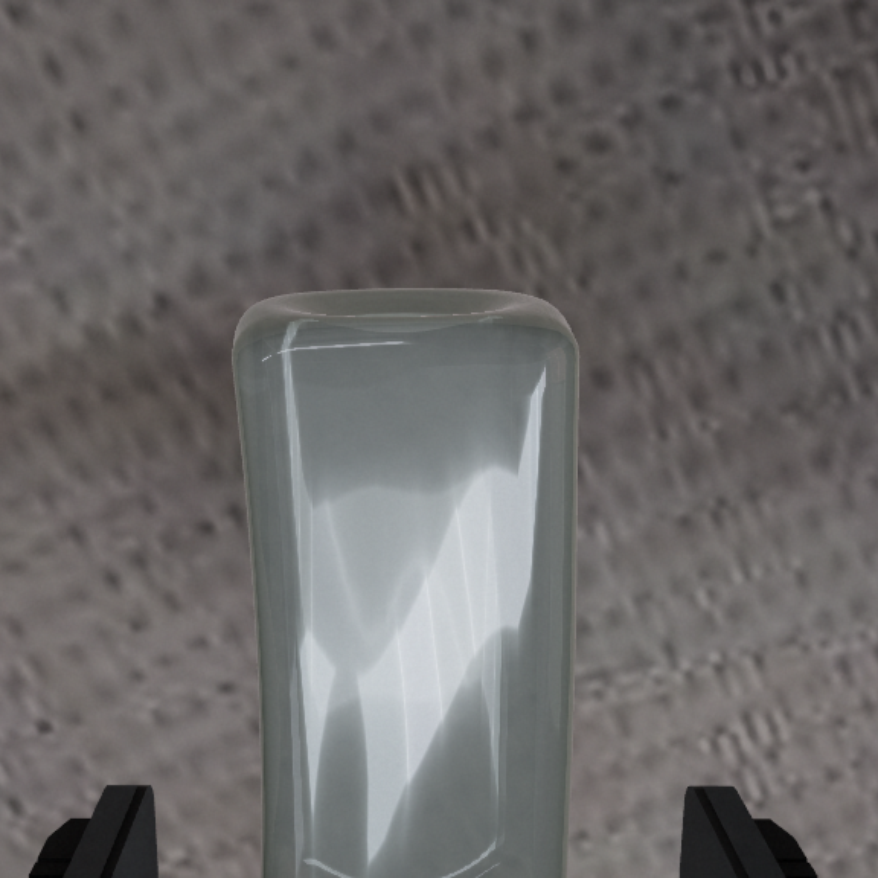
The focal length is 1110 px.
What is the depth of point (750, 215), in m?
0.224
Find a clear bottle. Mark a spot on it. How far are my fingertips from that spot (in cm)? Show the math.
Where the fingertips would meet: pixel (418, 815), depth ≈ 18.6 cm
Clear bottle: pixel (470, 674), depth ≈ 18.0 cm
Ahead = object depth − fingertip depth = 18.0 − 18.6 = -0.6 cm
Right of the fingertips ≈ 0.8 cm
Down from the fingertips ≈ -2.5 cm
Total distance = √(ahead² + right² + down²) = √((-0.6)² + 0.8² + (-2.5)²) = 2.7 cm
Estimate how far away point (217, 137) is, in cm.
22.0
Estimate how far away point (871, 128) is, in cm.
22.0
